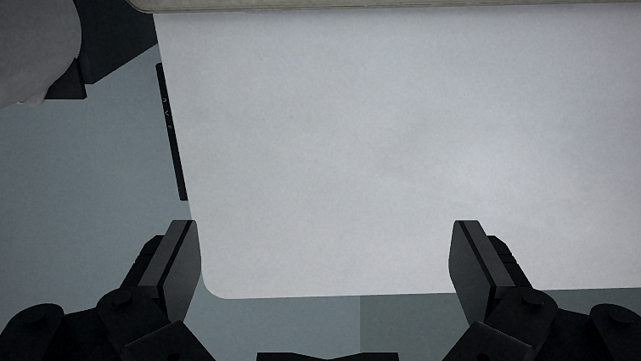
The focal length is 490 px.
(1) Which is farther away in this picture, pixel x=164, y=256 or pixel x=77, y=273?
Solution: Pixel x=77, y=273
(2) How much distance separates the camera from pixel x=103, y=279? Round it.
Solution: 1.5 m
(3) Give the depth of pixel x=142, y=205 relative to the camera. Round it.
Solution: 1.4 m
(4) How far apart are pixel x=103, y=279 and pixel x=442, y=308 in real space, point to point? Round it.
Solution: 1.1 m
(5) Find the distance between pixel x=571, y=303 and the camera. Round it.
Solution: 1.6 m
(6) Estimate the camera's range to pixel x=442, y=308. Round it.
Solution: 1.6 m
